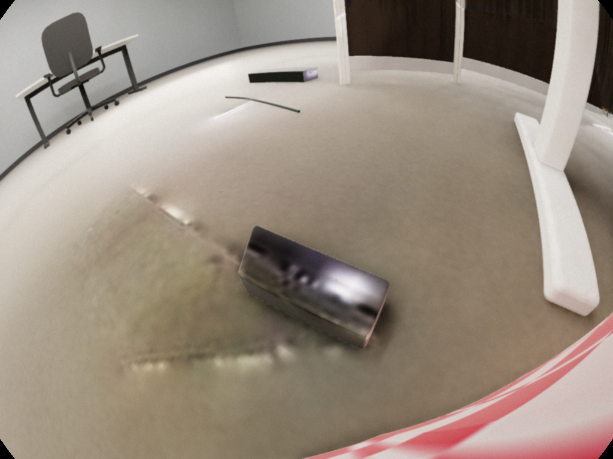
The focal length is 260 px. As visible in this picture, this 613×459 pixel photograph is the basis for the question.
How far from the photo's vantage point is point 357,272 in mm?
192

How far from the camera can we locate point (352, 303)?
0.569 ft

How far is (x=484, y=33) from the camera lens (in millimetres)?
595

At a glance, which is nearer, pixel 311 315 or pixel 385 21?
pixel 311 315

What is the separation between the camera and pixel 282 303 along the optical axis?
0.626 feet

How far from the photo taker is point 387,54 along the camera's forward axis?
71.4 centimetres

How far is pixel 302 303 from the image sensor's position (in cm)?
17.8

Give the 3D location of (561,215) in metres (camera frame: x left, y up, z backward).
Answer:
(-0.311, 0.017, -0.202)

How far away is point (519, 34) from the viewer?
19.75 inches

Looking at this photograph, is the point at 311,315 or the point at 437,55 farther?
the point at 437,55

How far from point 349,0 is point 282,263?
0.846 meters

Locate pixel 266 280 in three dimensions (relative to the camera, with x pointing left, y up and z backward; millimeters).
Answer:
(31, -40, -197)

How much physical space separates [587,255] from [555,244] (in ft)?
0.169

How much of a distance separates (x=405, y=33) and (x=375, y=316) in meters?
0.943

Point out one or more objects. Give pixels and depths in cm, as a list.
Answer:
- long black box (261, 76): 93.4 cm

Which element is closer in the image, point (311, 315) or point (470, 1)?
point (311, 315)

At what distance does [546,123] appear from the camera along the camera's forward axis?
25.9 centimetres

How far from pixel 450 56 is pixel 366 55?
1.214 ft
